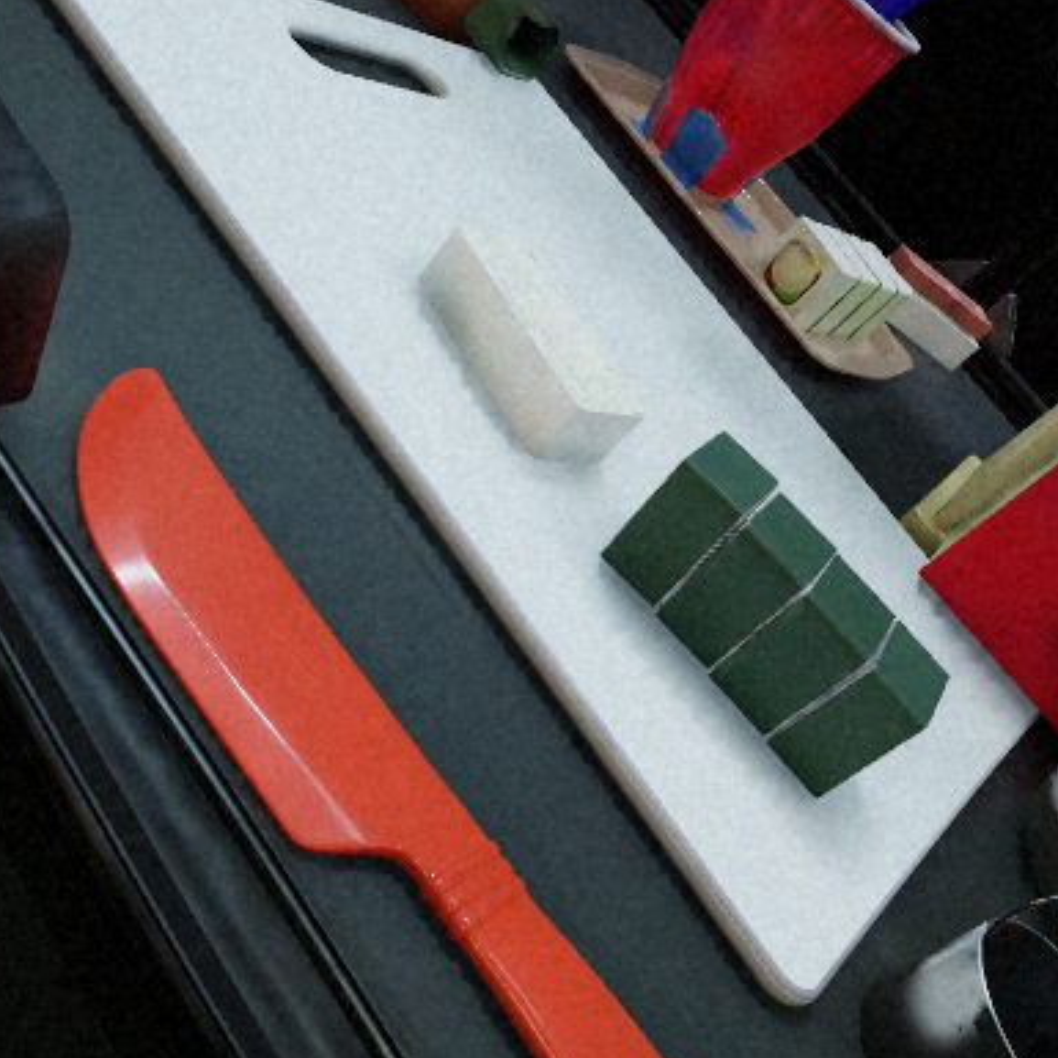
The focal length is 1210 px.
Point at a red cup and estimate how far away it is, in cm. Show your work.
Pixel: (779, 12)
Opposite edges: (698, 16), (826, 129)
Size in pixels = sqrt((826 - 698)^2 + (129 - 16)^2) = 171 px
Physical size ≈ 8.3 cm
Depth = focal length * physical size / size in pixels = 1210 * 8.3 / 171 = 58.7 cm
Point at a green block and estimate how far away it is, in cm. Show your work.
Pixel: (669, 556)
Opposite edges: (625, 579), (749, 455)
Size in pixels = sqrt((749 - 625)^2 + (579 - 455)^2) = 175 px
Physical size ≈ 4.8 cm
Depth = focal length * physical size / size in pixels = 1210 * 4.8 / 175 = 33.2 cm
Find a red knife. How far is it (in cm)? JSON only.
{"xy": [177, 531], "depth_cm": 23.9}
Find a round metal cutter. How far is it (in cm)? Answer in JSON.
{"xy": [938, 1051], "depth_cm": 26.8}
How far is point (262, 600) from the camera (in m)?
0.24
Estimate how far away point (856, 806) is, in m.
0.34
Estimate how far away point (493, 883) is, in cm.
23.2
